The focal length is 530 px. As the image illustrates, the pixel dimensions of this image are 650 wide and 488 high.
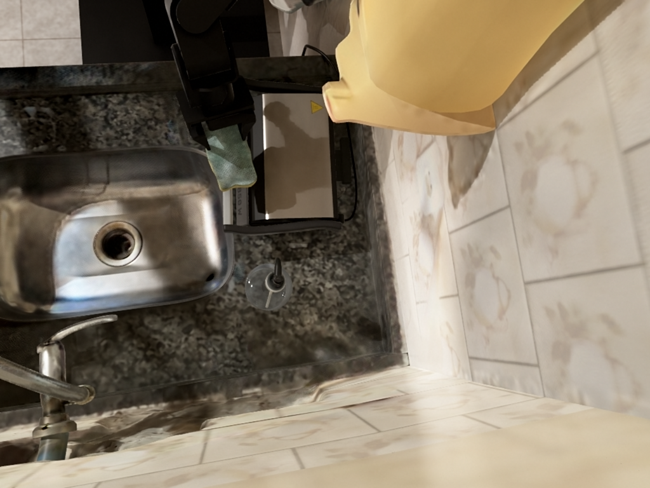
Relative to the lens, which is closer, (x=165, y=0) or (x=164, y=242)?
(x=165, y=0)

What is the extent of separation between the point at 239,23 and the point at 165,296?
1.130 m

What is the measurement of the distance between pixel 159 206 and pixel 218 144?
34.5 cm

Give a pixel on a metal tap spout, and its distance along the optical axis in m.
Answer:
[44,385], 0.571 m

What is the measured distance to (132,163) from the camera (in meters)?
1.035

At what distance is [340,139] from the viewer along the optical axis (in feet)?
3.379

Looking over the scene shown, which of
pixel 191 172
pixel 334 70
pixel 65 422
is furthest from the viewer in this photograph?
pixel 191 172

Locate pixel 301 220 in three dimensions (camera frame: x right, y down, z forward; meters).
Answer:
(-0.041, -0.041, 0.934)

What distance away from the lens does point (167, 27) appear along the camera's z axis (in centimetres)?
170.6

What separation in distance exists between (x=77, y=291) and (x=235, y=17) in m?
1.164

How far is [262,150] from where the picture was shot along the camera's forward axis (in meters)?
0.929

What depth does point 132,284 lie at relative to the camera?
42.69 inches

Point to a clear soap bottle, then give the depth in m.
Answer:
[266, 277], 0.821 m

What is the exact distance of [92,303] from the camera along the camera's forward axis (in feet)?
3.467

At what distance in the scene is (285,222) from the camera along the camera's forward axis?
37.33 inches

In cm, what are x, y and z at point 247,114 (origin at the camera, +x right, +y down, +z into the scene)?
(-11.3, -18.9, 77.2)

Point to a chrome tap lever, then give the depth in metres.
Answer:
(62, 332), 0.694 metres

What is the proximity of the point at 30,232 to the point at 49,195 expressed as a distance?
0.276ft

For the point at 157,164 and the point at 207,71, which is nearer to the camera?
the point at 207,71

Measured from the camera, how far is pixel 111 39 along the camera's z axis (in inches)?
68.11
